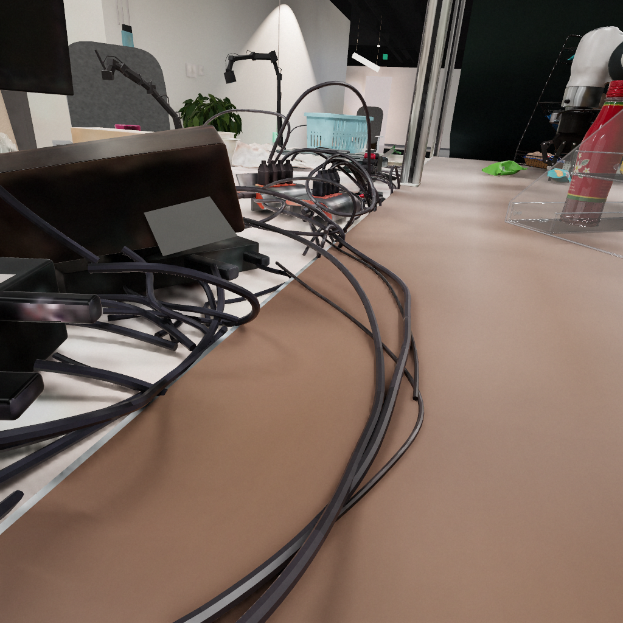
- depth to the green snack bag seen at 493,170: 130 cm.
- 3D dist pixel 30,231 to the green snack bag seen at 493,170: 132 cm.
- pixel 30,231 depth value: 25 cm.
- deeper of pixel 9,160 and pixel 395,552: Pixel 9,160.
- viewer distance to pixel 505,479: 16 cm.
